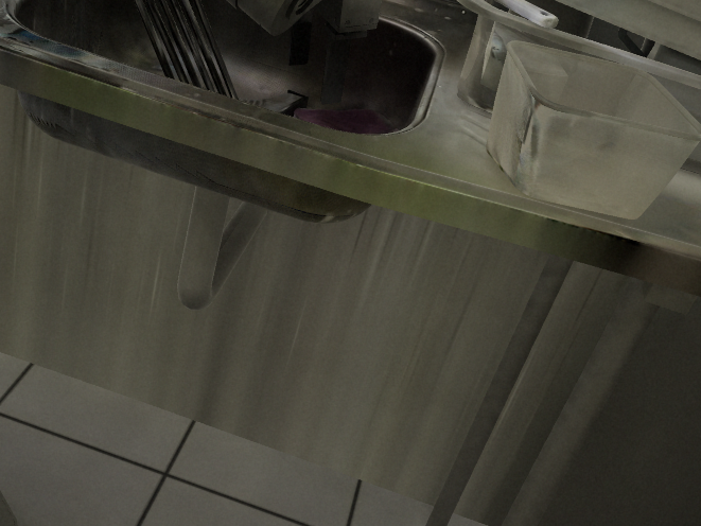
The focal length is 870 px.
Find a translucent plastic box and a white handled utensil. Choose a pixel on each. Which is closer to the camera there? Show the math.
Translucent plastic box: pixel (559, 110), depth ≈ 62.7 cm
White handled utensil: pixel (536, 13), depth ≈ 77.8 cm
Compare the depths: 62.7 < 77.8
Answer: translucent plastic box
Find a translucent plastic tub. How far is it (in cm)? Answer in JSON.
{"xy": [610, 7], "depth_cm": 79.0}
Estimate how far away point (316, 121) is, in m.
1.005
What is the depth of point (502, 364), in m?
1.265
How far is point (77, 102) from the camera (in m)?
0.709
